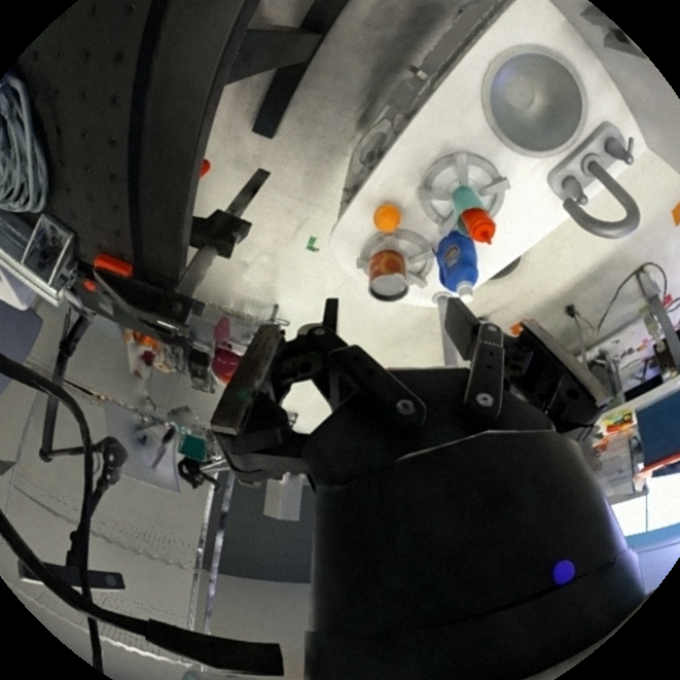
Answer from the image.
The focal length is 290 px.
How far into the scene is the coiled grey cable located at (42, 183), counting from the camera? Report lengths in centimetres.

9.7 centimetres

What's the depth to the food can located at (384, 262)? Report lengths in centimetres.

43.0 centimetres

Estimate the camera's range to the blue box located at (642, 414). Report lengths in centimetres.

71.3 centimetres

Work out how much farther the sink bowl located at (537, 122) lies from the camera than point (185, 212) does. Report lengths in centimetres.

10.9 centimetres

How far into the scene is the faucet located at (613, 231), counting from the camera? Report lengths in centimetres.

19.1 centimetres

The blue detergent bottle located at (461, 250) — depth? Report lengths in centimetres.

38.5 centimetres

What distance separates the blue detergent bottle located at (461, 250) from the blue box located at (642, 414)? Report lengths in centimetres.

127.0 centimetres

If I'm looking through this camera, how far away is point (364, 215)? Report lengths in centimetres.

42.0 centimetres

